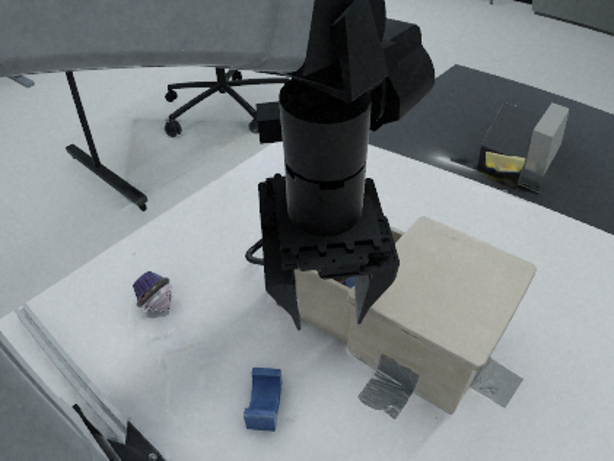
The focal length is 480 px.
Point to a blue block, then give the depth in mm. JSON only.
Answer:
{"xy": [266, 377], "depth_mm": 475}

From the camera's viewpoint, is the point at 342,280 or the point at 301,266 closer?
the point at 301,266

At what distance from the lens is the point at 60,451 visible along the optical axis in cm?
21.8

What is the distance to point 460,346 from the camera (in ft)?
1.319

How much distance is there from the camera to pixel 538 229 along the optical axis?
2.187 ft

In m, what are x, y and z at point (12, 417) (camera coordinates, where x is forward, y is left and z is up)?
(0.186, 0.136, -0.093)

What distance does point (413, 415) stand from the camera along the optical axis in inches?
18.24

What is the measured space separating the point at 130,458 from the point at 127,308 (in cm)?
22.6

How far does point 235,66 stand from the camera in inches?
7.92

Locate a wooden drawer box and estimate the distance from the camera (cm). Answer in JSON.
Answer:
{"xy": [457, 330], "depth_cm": 41.6}

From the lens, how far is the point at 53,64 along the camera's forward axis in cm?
13.8

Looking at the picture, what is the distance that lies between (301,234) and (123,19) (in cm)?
22.2

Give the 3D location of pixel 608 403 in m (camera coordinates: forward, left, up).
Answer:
(0.445, -0.345, -0.194)

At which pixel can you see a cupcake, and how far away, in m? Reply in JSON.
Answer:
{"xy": [152, 283], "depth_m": 0.552}

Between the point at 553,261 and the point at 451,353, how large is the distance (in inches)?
12.36

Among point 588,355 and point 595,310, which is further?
point 595,310

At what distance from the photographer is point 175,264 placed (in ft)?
2.106

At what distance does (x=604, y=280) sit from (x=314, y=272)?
41.7 cm

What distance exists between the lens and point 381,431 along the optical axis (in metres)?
0.451

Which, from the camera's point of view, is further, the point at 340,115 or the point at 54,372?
the point at 54,372
